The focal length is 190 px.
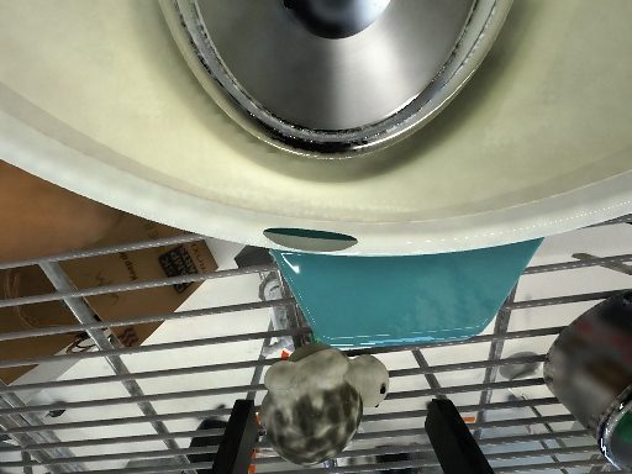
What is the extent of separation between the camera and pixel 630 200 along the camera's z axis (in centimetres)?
1.6

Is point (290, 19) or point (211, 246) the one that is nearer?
point (290, 19)

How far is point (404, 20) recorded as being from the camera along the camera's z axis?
53 mm

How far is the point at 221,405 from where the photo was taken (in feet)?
4.029

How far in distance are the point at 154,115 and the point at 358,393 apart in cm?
11.9

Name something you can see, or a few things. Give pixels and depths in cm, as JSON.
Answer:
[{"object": "white spotted toy", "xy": [321, 380], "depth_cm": 7.7}]

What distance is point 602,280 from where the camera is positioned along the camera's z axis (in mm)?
899

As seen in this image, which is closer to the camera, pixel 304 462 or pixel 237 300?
pixel 304 462

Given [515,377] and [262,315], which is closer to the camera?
[262,315]

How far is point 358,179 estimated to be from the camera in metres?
0.067

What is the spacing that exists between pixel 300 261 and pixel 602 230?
1.489m

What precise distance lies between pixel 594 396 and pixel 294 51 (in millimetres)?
183

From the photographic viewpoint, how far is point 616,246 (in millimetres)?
840

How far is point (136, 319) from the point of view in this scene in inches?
3.85

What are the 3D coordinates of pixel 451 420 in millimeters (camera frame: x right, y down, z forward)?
(54, 74, 75)

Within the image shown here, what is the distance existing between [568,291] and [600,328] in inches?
55.64

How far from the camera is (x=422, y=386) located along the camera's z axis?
1.153 meters

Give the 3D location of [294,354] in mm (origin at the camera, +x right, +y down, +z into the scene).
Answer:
(-11, 61, 96)
